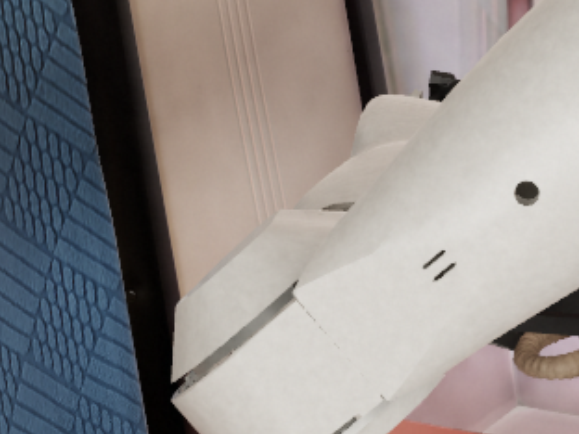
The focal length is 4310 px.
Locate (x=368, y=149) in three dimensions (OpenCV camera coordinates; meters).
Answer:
(0.040, -0.034, 2.190)

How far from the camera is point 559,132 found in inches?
72.02

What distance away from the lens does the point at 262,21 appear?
2.642 metres

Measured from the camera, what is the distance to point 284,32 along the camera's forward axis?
266.9 centimetres

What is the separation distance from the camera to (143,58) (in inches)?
98.27

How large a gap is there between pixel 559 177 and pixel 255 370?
0.166m

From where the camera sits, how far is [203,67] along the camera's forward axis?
8.431 ft

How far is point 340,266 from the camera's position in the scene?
186.7 centimetres

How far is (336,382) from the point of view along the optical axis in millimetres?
1884

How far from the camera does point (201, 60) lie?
2.568m

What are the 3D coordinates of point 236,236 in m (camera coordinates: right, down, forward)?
(-0.032, 0.012, 2.602)

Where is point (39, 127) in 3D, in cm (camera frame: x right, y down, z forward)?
(-13.9, -5.0, 239.0)

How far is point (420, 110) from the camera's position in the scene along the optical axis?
88.33 inches
